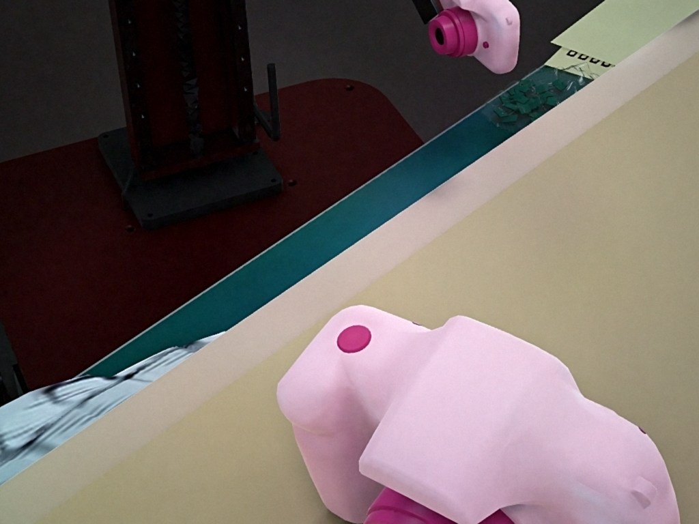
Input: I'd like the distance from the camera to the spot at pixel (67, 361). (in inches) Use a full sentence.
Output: Looking through the camera, the spot at pixel (67, 361) is about 69.8 inches away.
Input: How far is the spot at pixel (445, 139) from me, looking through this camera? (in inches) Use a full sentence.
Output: From where the picture was taken, the spot at pixel (445, 139) is about 52.1 inches away.
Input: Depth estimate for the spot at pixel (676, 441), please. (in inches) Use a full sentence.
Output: In camera coordinates, the spot at pixel (676, 441) has a depth of 15.9 inches.
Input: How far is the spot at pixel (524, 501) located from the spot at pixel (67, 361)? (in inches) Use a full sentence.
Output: Between the spot at pixel (524, 501) and the spot at pixel (67, 361), the distance is 58.2 inches.
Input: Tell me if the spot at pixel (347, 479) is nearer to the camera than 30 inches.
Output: yes
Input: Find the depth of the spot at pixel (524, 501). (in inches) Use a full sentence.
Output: Relative to the camera, the spot at pixel (524, 501) sits at a depth of 13.1 inches.
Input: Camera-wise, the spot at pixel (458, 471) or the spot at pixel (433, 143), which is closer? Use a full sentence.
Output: Between the spot at pixel (458, 471) and the spot at pixel (433, 143), the lens is nearest to the spot at pixel (458, 471).
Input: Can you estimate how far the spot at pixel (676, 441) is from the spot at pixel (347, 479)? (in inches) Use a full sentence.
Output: The distance from the spot at pixel (347, 479) to the spot at pixel (676, 441) is 3.3 inches.
